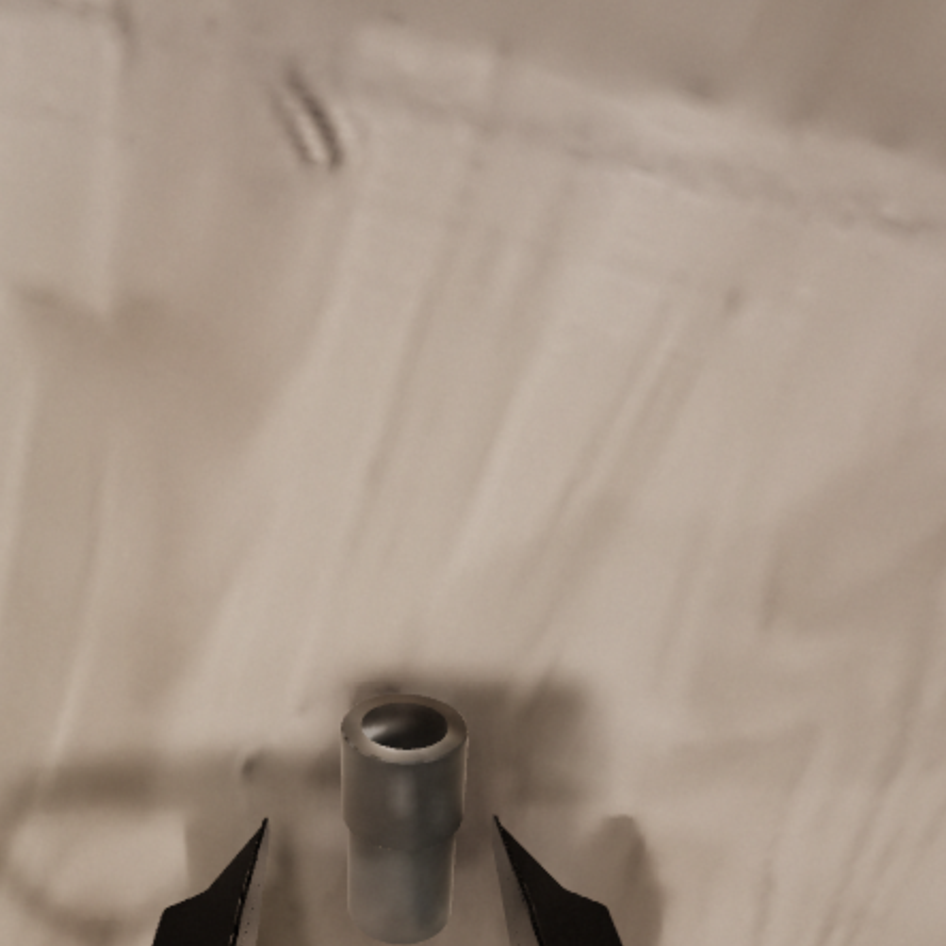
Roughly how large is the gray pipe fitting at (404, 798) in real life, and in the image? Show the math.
Actual size ~ 4.6 cm
Endpoints: (404, 695), (404, 943)
Size in the image = 943 - 695 = 248 px
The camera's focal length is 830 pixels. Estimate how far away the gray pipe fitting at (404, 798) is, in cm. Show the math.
Depth = focal length * actual size / size in the image = 830 * 4.6 / 248 = 15.4 cm
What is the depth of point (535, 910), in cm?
12.3
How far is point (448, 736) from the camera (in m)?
0.147
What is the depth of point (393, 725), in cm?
15.9
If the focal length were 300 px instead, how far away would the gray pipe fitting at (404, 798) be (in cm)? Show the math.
Depth = focal length * actual size / size in the image = 300 * 4.6 / 248 = 5.6 cm
